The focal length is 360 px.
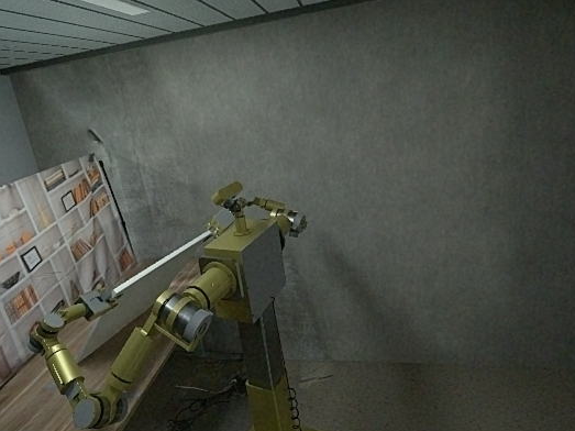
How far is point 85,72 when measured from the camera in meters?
2.362

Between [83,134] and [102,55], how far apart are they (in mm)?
608

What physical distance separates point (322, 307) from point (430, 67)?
1.730m

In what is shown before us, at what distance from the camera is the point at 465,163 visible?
2213 mm

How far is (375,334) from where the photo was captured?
272.2cm

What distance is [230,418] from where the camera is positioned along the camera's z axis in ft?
8.070

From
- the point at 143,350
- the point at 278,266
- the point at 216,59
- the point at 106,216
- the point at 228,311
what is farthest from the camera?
the point at 106,216

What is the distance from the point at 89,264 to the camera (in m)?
2.272

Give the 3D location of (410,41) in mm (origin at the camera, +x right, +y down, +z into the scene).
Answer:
(691, -987, 2015)

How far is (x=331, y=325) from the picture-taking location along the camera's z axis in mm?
2757

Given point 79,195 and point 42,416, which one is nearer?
point 42,416

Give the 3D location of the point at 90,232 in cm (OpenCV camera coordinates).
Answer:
(-127.6, 10.6, 228.6)

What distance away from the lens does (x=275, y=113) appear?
2.274 metres

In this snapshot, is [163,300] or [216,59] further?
[216,59]

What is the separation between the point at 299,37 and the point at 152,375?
1.940 meters

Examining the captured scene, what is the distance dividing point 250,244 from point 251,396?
73.0 cm

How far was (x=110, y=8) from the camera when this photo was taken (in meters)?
1.371
